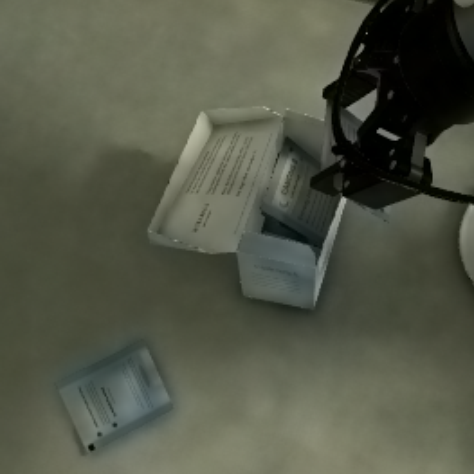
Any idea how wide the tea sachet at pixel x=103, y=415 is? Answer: It's about 3.2 inches across.
